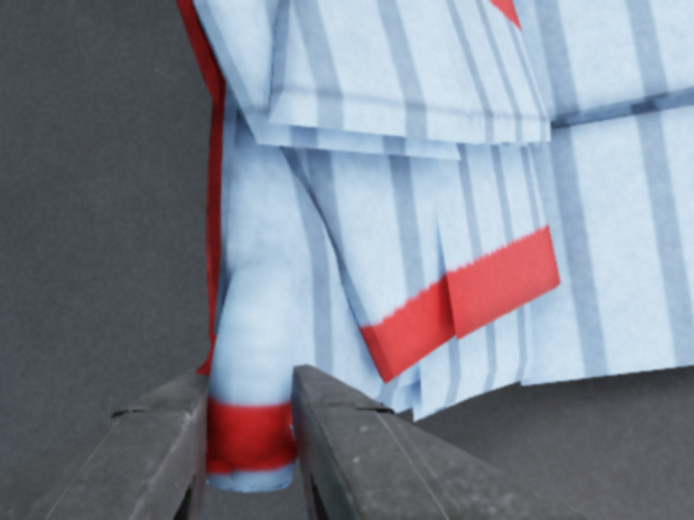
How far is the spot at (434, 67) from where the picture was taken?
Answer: 8 inches
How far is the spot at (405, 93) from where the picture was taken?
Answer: 7 inches
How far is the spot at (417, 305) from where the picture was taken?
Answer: 8 inches
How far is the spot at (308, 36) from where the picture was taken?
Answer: 7 inches
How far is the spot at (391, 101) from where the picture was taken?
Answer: 7 inches
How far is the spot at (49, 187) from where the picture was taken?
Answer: 15 inches
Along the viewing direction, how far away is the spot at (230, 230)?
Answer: 6 inches
